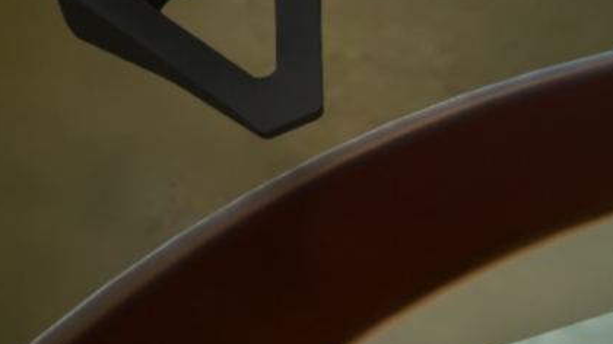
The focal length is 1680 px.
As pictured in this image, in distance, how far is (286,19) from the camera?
0.379 m

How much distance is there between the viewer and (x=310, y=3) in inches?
14.99

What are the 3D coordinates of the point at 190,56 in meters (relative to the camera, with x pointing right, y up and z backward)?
(-0.026, 0.026, -0.376)

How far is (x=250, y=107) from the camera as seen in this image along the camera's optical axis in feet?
1.194

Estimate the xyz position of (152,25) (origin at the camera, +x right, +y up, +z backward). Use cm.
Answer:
(-3.5, 3.3, -38.4)

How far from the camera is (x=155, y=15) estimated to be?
0.386 meters

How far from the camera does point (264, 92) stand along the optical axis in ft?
1.200

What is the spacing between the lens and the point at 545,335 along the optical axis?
33.0cm

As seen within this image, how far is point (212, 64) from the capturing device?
1.224ft

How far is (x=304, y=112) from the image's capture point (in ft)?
1.185

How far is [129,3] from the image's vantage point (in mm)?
390
